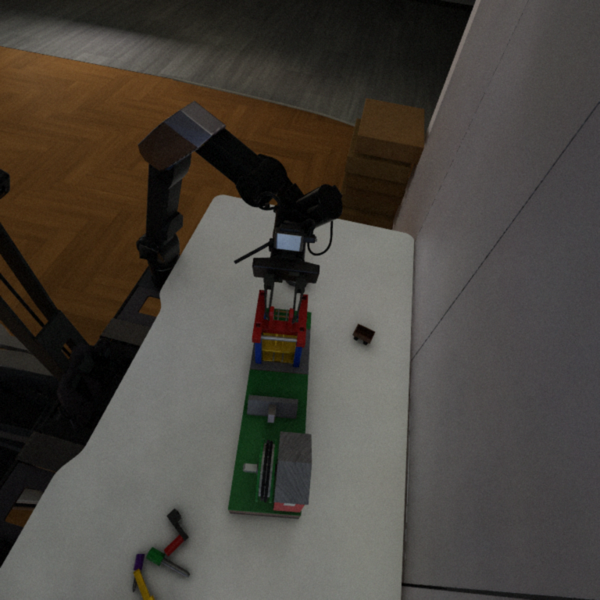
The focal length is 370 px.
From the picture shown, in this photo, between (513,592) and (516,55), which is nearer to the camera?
(513,592)

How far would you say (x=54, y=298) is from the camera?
171.1cm

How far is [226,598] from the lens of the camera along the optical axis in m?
0.54

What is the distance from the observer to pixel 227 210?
1.05 metres

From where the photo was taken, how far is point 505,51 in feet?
2.17

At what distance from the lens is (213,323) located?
82.3 cm

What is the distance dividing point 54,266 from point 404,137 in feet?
5.88

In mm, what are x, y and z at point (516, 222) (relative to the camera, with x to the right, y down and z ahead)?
(282, -102, 479)

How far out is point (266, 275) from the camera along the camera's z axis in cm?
59.3

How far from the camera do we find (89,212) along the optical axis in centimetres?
206.3

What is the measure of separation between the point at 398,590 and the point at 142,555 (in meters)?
0.40

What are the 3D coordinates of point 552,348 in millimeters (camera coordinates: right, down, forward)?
(242, 47, 350)

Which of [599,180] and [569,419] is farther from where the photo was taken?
[599,180]

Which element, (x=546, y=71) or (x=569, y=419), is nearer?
(x=569, y=419)

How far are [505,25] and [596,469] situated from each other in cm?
79.5

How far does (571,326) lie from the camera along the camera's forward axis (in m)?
0.33

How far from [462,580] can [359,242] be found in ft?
2.53
